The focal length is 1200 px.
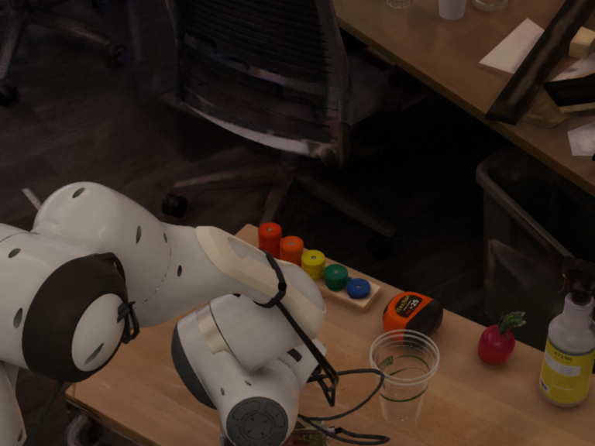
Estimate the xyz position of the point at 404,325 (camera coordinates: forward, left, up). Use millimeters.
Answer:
(1754, -156, -150)

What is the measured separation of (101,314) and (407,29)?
194.0 centimetres

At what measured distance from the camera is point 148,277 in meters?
1.120

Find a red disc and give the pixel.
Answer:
(276, 228)

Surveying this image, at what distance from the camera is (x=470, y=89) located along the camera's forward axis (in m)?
2.609

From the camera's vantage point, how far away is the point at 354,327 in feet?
5.960

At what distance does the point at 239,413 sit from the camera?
131.7 cm

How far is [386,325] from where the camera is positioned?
1.775 metres

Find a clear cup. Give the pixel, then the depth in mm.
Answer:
(421,355), 1650 mm

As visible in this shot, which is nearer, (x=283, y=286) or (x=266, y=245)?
(x=283, y=286)

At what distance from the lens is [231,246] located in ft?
4.039

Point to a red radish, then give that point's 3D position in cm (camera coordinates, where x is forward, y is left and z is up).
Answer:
[493, 347], at (172.0, -28.2, -17.8)

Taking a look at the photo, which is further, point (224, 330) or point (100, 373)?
point (100, 373)

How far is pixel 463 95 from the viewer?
2591mm

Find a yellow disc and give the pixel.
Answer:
[318,262]

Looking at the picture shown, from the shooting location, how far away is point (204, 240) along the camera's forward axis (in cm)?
120.2

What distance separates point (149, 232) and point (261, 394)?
0.949ft

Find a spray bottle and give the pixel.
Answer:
(569, 367)

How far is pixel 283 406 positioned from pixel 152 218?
304 millimetres

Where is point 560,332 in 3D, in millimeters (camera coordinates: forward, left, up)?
(1617, -355, -148)

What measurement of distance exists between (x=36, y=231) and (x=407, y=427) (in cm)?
76.8

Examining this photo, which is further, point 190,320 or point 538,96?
point 538,96
